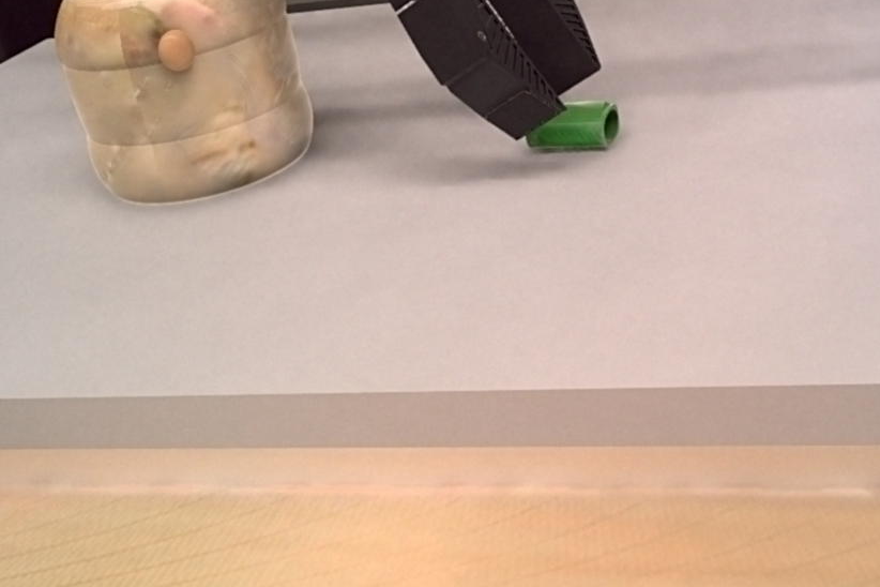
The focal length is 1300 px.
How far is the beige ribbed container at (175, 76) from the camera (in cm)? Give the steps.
Real span ≈ 10.3 cm
Edges: (75, 105), (296, 49)
Apparent span = sqrt((296 - 75)^2 + (105 - 49)^2) = 228 px
Distance = focal length * real span / apparent span = 1300 * 10.3 / 228 = 58.7 cm
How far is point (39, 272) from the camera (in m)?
0.554
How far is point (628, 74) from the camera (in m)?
0.670
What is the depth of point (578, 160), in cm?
57.1
